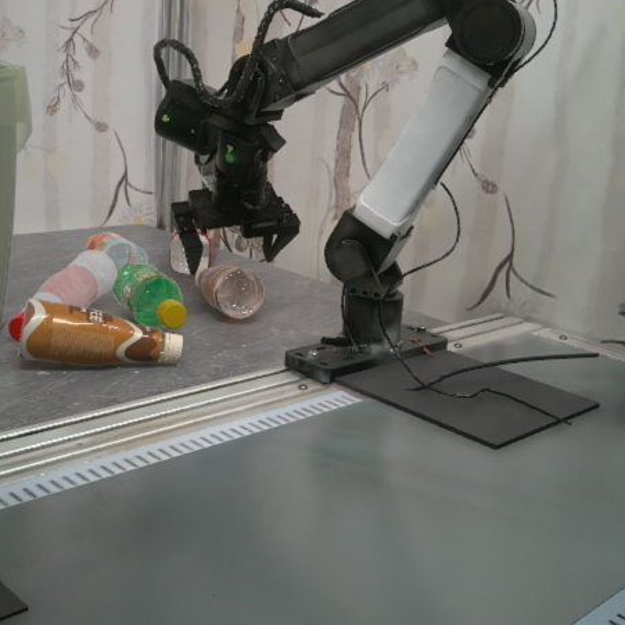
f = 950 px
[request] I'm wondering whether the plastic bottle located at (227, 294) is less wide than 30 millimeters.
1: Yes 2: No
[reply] 2: No
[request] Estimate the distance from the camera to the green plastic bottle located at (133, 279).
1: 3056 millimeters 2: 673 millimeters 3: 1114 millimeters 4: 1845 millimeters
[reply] 3: 1114 millimeters
